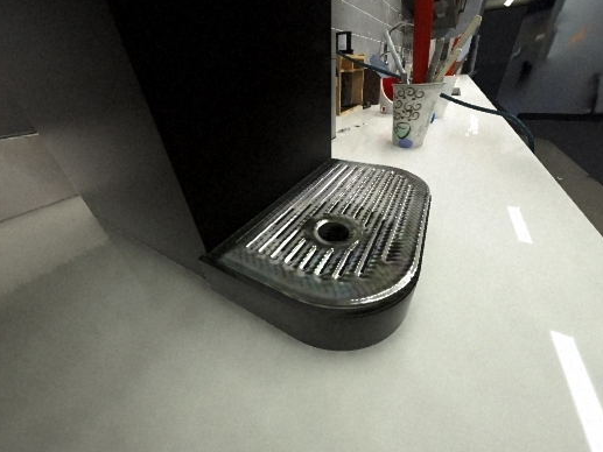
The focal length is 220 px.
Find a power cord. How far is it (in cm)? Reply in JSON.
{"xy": [486, 111], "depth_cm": 45.4}
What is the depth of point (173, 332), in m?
0.142
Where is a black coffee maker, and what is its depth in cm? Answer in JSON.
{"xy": [233, 46], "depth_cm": 13.0}
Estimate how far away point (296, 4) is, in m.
0.171
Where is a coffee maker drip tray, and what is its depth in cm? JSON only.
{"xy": [353, 259], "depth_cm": 13.4}
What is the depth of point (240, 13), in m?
0.130
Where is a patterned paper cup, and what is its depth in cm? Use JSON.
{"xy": [411, 100], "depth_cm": 38.3}
